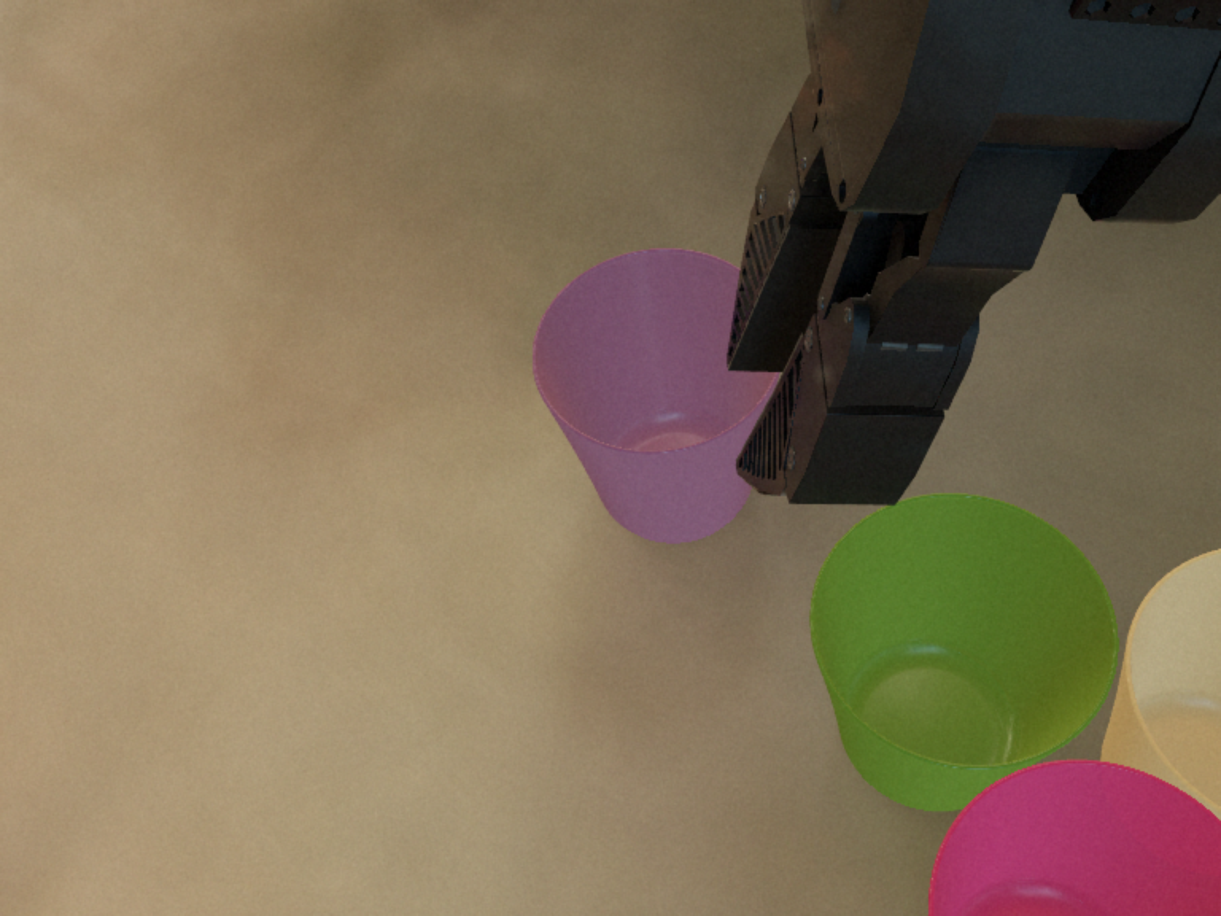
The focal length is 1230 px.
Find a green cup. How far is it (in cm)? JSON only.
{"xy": [914, 681], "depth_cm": 39.8}
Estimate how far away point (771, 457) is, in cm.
28.5
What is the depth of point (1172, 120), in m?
0.17
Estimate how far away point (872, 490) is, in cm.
26.7
